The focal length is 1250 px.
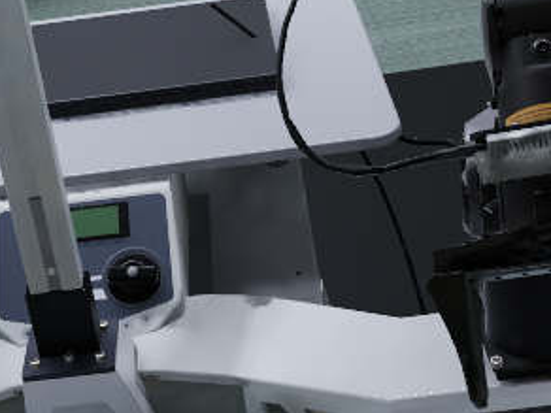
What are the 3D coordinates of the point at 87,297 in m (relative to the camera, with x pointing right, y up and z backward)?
(-0.139, -0.067, -0.920)

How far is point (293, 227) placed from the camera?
1258mm

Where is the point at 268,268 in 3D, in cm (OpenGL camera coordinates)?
(-0.7, -5.9, -119.6)

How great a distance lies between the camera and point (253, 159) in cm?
111.8

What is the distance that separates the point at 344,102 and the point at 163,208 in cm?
21.4

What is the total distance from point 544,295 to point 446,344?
0.103 metres

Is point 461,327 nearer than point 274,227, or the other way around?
point 461,327

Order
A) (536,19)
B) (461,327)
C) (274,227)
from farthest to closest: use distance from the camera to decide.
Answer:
(274,227) → (536,19) → (461,327)

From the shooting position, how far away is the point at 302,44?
132.3 centimetres

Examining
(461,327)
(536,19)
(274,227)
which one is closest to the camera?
(461,327)

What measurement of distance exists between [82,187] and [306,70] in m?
0.276

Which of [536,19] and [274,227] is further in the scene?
[274,227]

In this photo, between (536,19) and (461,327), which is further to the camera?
(536,19)

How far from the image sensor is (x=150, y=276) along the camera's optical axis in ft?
3.425

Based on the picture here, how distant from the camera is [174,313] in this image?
105.0 cm

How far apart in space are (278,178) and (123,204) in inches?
11.57

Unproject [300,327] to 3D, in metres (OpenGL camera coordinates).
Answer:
(0.021, -0.101, -1.049)

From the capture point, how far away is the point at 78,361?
3.078ft

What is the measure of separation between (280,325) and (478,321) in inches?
14.56

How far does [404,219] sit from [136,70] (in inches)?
57.38

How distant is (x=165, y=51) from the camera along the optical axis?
1295 millimetres

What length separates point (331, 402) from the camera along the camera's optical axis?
37.07 inches

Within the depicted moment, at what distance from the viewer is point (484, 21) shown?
76.4cm
